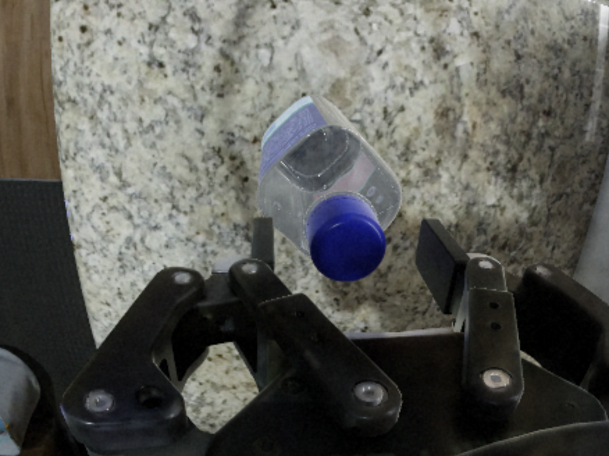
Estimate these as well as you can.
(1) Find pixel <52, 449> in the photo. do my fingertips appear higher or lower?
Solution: The fingertips are higher in the photo.
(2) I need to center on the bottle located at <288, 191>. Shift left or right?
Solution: The bottle located at <288, 191>? left.
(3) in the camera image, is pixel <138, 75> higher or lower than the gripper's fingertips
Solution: Pixel <138, 75> is higher in the camera image.
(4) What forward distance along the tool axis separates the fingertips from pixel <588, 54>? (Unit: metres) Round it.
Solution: 0.17 m in the pointing direction.
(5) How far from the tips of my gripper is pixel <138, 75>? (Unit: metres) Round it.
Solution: It's 0.22 m.
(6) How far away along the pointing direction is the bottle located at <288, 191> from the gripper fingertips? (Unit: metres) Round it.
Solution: Estimated 0.03 m.
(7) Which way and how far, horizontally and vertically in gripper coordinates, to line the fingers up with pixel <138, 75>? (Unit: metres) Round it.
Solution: The sideways and vertical offset from the gripper's axis to pixel <138, 75> is 0.13 m to the left and 0.05 m up.
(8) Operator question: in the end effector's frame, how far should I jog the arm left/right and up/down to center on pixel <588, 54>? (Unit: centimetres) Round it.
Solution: It's 26 cm to the right and 8 cm up in the gripper's frame.
